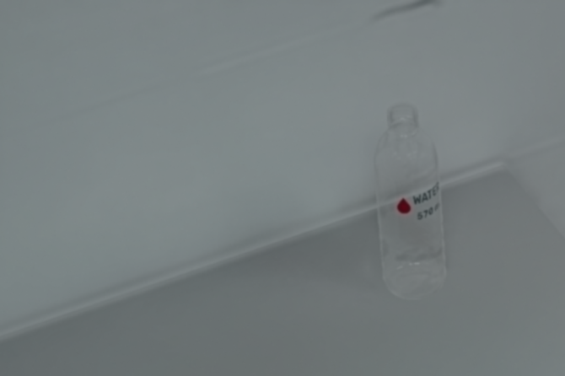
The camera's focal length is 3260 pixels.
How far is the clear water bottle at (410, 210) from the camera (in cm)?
326.0
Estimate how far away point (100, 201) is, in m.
3.27
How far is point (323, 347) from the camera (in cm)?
328.5
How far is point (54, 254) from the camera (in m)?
3.28
